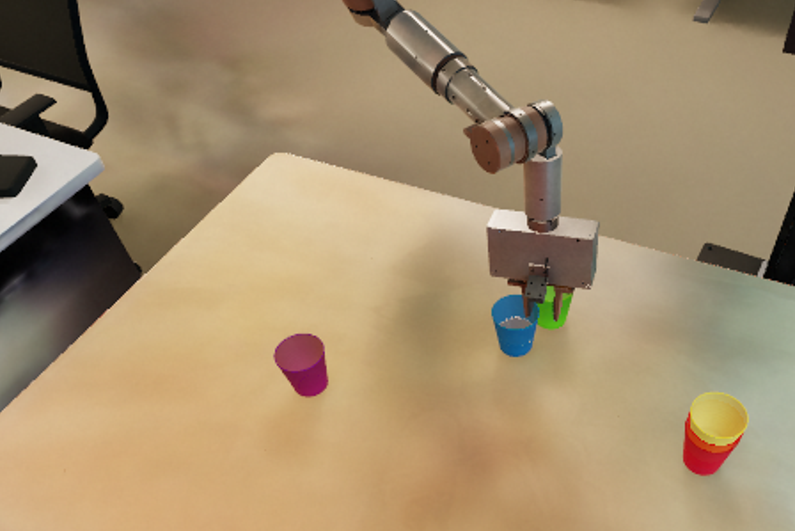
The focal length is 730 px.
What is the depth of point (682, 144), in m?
2.722
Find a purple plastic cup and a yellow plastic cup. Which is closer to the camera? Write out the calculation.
Purple plastic cup: at (304, 366), depth ≈ 115.6 cm
Yellow plastic cup: at (732, 420), depth ≈ 99.6 cm
Depths: 99.6 < 115.6
Closer to the camera: yellow plastic cup
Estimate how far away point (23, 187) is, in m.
1.452
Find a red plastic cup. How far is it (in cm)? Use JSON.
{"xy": [696, 464], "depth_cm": 101.1}
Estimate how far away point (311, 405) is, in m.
1.127
